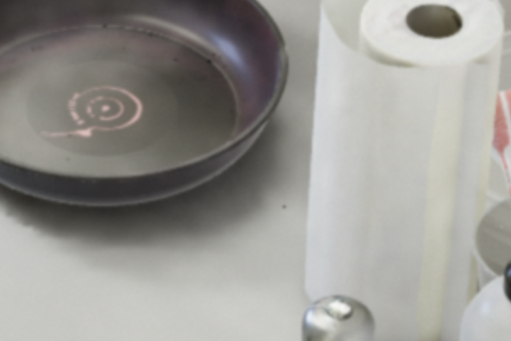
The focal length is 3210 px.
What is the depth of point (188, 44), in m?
2.796
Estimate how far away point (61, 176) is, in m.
2.569
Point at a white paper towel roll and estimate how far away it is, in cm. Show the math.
Location: (420, 142)
Opposite edges: (312, 146), (490, 157)
Span in the image = √((490 - 312)² + (157 - 146)²) = 178 px
True span ≈ 13.6 cm
Distance = focal length × true span / span in the image = 3210 × 13.6 / 178 = 245.3 cm
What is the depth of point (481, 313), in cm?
230.4
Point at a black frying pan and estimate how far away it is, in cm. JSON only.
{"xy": [46, 48], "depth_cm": 279.2}
